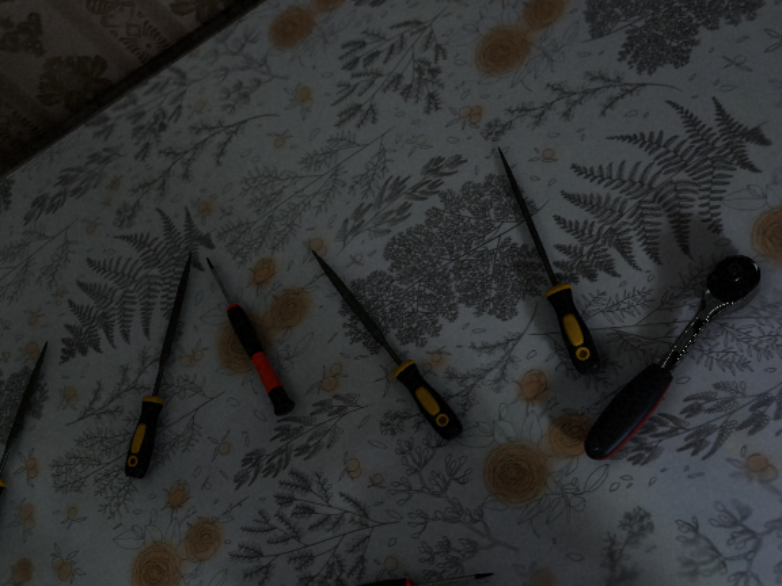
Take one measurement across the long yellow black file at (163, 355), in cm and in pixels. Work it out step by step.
True size ≈ 17.7 cm
Edges: (133, 478), (190, 252)
Size in pixels = √((190 - 133)² + (478 - 252)²) = 233 px
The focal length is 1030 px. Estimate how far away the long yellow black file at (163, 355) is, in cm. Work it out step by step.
Depth = focal length · true size / size in pixels = 1030 · 17.7 / 233 = 78.2 cm
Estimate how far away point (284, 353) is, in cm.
73.3
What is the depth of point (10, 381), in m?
0.833
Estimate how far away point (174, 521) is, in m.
0.725
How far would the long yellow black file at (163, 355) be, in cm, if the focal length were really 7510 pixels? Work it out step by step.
Depth = focal length · true size / size in pixels = 7510 · 17.7 / 233 = 570.5 cm
